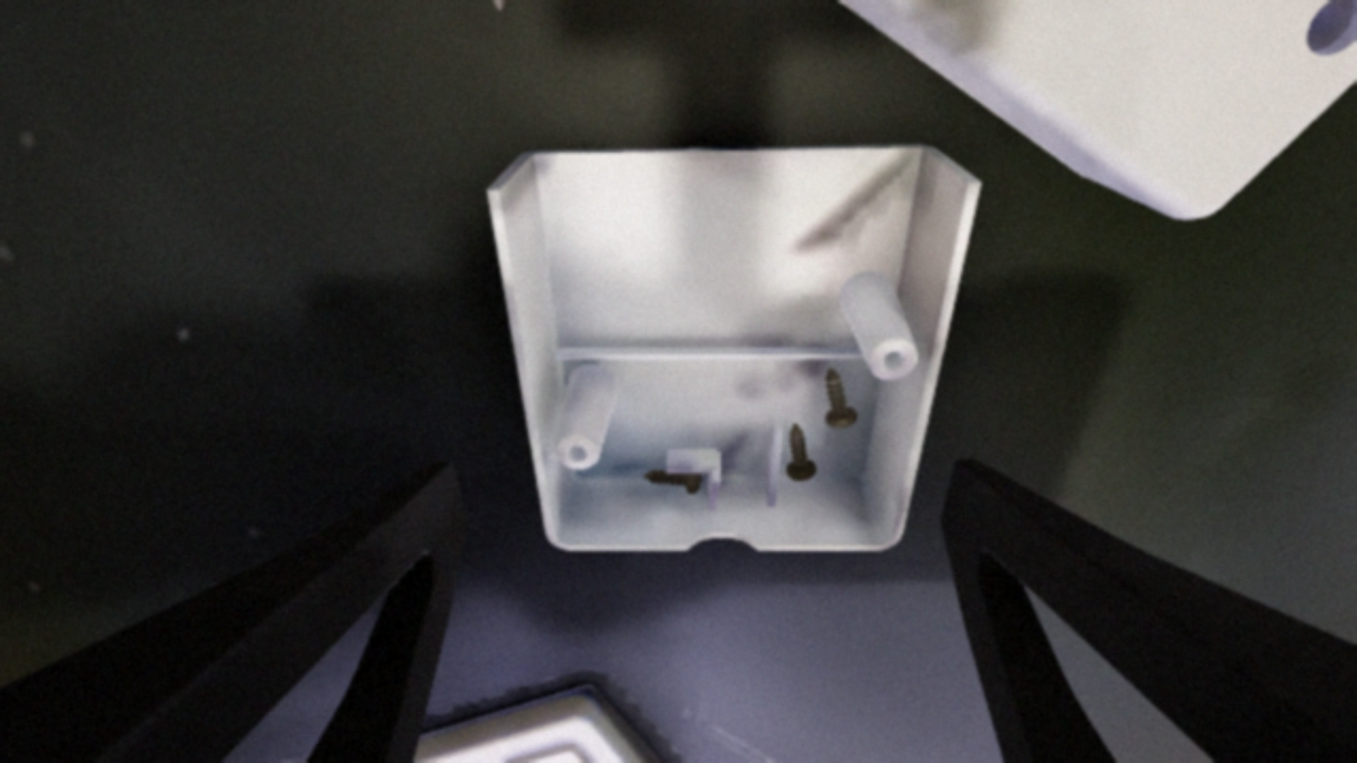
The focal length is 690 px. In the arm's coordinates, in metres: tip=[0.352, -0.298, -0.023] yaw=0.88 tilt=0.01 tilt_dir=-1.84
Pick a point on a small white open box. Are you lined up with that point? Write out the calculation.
Small white open box: pixel (738, 297)
Spot straight below the gripper: (701, 442)
Error right in the picture ~ 0.006 m
Error up in the picture ~ 0.029 m
Picture right, in the arm's axes = (cos(yaw), sin(yaw)) = (cos(0.88), sin(0.88)) = (0.637, 0.771)
Picture up, in the arm's axes = (-sin(yaw), cos(yaw)) = (-0.771, 0.637)
Move = error right * picture right + error up * picture up = 0.006 * (0.637, 0.771) + 0.029 * (-0.771, 0.637) = (-0.019, 0.023) m
New position = tip + move = (0.352, -0.298) + (-0.019, 0.023) = (0.333, -0.275) m
Length of the move = sqrt((-0.019)**2 + 0.023**2) = 0.030 m
Lined up (within 0.02 m)? 0.030 >= 0.02, so no
